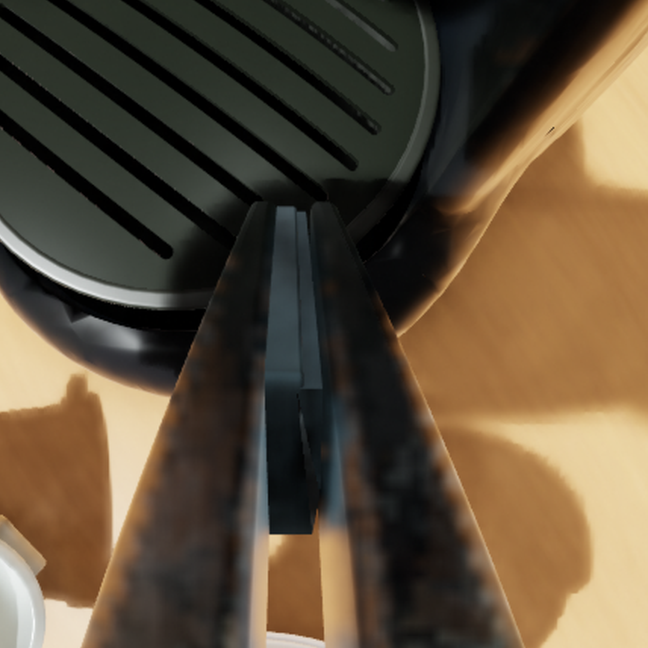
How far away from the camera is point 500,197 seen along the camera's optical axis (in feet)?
0.35

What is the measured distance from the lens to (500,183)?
9.9 cm

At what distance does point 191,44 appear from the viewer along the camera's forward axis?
0.337 ft

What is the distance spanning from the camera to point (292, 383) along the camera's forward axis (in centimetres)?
3.7

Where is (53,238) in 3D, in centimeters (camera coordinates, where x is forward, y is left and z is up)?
(9.2, 5.8, 1.8)

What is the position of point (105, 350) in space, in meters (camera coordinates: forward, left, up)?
(0.099, 0.048, -0.006)

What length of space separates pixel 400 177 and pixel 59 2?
9.7cm

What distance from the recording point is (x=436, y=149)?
0.352 feet

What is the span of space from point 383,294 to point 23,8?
10.9cm

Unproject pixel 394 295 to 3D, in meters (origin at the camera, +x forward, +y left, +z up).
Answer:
(0.105, -0.015, 0.006)

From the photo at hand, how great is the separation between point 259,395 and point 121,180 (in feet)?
0.26

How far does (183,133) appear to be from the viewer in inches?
3.72

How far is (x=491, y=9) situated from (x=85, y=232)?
0.09 meters

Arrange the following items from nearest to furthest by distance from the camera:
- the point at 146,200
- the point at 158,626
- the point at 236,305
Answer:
the point at 158,626 < the point at 236,305 < the point at 146,200

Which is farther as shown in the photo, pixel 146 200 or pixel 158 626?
pixel 146 200

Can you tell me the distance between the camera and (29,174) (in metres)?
0.09

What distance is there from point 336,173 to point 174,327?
0.172 feet

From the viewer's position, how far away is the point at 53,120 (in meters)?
0.09

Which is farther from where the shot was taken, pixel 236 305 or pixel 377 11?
pixel 377 11

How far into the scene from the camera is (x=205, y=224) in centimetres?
10.7

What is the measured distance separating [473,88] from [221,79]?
0.174ft

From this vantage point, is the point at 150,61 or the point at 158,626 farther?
the point at 150,61

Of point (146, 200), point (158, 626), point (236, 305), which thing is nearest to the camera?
point (158, 626)
